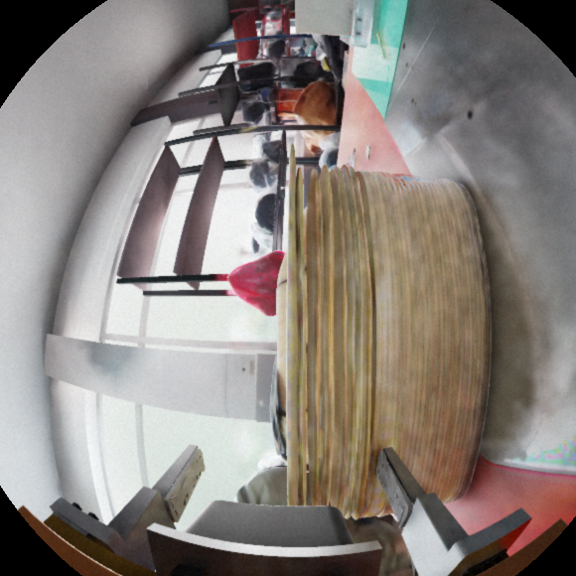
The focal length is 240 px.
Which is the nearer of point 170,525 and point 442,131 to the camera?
point 170,525

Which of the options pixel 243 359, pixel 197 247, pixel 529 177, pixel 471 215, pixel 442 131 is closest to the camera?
pixel 529 177

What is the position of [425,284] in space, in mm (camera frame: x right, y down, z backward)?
(80, -3, -127)

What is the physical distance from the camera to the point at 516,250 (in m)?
0.093

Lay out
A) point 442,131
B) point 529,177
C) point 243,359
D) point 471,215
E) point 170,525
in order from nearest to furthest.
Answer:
point 170,525, point 529,177, point 471,215, point 442,131, point 243,359

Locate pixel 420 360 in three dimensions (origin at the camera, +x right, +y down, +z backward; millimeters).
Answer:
(76, 41, -120)

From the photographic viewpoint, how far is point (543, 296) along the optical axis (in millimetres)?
73

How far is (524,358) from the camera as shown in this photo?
83 mm

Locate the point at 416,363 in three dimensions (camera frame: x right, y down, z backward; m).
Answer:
(0.073, 0.043, -0.120)

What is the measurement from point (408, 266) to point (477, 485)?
0.166 metres

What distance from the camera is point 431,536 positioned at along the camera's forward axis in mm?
35

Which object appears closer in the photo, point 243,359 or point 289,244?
point 289,244

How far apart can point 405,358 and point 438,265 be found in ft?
0.194

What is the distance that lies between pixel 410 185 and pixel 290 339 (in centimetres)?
12.8

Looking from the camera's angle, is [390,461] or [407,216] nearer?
[390,461]

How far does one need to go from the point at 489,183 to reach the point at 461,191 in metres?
0.026

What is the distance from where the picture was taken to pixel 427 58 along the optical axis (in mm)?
131

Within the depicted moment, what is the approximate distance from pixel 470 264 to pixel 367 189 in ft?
0.272

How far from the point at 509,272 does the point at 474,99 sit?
0.411ft

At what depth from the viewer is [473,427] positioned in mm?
106

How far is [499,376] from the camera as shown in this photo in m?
0.102

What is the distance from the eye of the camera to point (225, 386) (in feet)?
4.478

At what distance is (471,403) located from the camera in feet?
0.363
